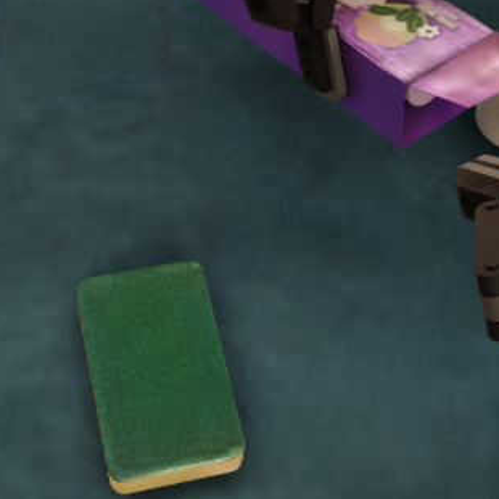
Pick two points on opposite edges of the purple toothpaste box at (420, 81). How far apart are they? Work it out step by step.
Physical size ≈ 7.3 cm
Edge pixels: (389, 140), (459, 8)
Size in pixels = √((459 − 389)² + (140 − 8)²) = 149 px
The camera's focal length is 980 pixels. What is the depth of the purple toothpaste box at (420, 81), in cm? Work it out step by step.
Distance from the camera = focal length × physical size / size in pixels = 980 × 7.3 / 149 = 48.0 cm
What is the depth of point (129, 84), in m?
0.62
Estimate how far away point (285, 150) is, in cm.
60.1
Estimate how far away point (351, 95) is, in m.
0.48
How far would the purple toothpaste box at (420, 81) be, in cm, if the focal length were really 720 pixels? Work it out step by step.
Distance from the camera = focal length × physical size / size in pixels = 720 × 7.3 / 149 = 35.3 cm
